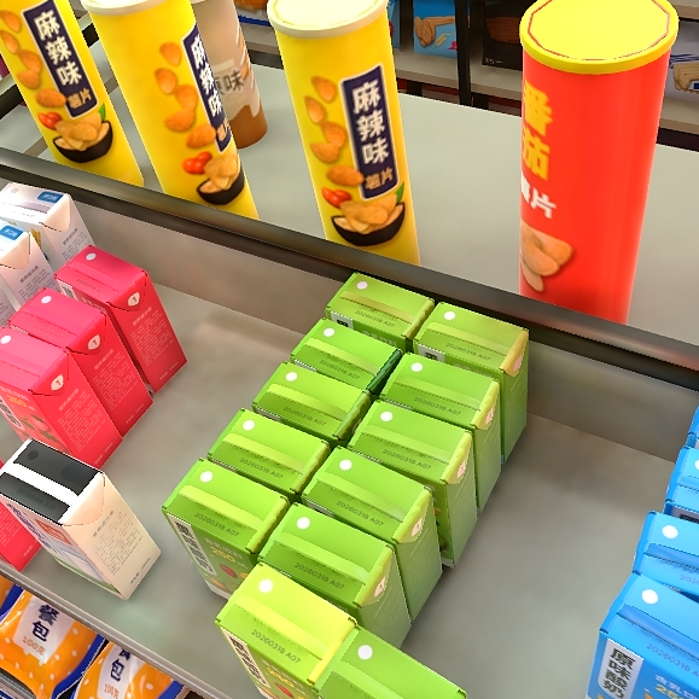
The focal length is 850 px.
> What's the depth of the red carton at pixel <45, 371> in this frame?
562 mm
> What is the distance between the yellow crisp can at pixel <366, 157> and the red carton at pixel <45, 371>, measured point to point?
256 mm
> Estimate, in the real 3D scene, the distance from the red crisp can at pixel <581, 227> to the yellow-green carton at pixel <309, 631>.
288 mm
